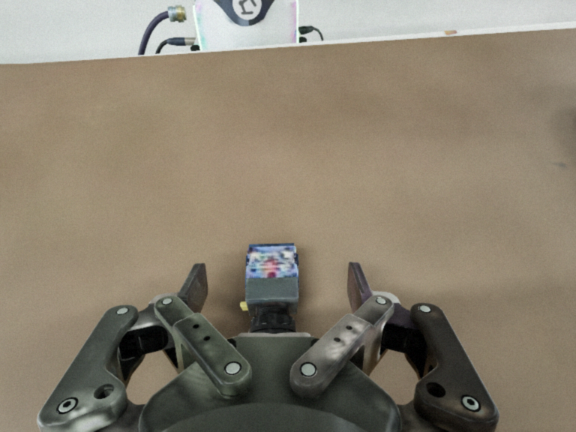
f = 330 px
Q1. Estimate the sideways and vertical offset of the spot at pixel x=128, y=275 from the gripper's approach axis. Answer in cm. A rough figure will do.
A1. Left by 11 cm / down by 2 cm.

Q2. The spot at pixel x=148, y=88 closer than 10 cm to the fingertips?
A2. No.

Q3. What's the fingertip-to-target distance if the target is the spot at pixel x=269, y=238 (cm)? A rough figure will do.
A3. Approx. 5 cm.

